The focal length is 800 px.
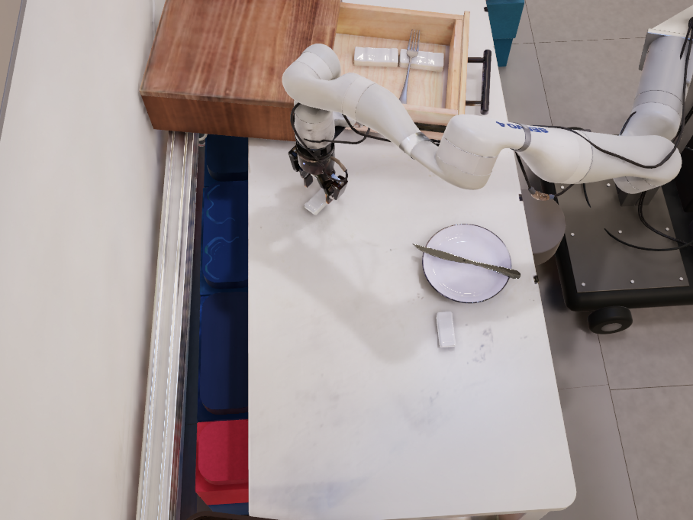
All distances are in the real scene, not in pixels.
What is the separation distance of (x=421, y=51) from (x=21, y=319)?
1.169m

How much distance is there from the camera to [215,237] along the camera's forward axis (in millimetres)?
1932

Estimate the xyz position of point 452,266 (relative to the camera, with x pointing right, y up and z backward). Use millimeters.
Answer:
(219, -14, -1653)

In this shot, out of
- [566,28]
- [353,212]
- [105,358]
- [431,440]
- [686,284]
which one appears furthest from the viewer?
[566,28]

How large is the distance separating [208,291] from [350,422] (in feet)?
1.857

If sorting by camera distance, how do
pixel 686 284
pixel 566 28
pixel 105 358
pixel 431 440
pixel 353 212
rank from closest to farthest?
pixel 105 358
pixel 431 440
pixel 353 212
pixel 686 284
pixel 566 28

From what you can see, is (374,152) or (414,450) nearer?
(414,450)

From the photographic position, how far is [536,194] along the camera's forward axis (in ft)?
4.522

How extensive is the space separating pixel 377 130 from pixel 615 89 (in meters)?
1.537

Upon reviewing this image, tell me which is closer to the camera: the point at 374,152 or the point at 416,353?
the point at 416,353

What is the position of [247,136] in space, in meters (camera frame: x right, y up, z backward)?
(-0.224, 0.281, -1.816)

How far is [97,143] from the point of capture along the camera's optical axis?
1.414 meters

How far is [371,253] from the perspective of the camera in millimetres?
1683

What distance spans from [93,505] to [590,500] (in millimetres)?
1232

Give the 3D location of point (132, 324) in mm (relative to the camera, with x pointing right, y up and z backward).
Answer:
(-427, -128, -1600)

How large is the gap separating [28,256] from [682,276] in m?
1.664

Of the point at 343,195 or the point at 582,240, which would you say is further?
the point at 582,240

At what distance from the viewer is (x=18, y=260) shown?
1.046m

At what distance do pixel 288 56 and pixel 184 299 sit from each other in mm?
575

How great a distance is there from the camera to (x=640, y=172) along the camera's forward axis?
1.391 m

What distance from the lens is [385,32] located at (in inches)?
74.67

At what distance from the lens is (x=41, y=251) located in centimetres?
112.7

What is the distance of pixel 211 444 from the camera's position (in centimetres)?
170.6
